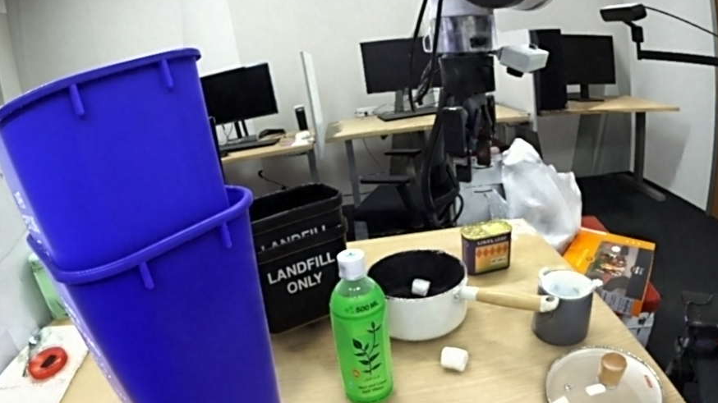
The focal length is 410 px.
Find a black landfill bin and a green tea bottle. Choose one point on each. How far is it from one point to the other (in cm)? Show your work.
Black landfill bin: at (324, 212), depth ~ 62.2 cm
Green tea bottle: at (361, 332), depth ~ 45.0 cm
Gap in the image plane ~ 15.0 cm
Depth gap = 62.2 - 45.0 = 17.2 cm
Straight-line distance = sqrt(gap in the image plane**2 + depth gap**2) = sqrt(15.0**2 + 17.2**2) = 22.8 cm
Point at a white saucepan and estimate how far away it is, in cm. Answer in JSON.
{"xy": [444, 272], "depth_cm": 69.1}
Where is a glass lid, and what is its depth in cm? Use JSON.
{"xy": [614, 392], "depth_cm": 37.1}
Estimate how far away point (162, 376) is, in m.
0.334
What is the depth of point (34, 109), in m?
0.235
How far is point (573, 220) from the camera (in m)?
1.003
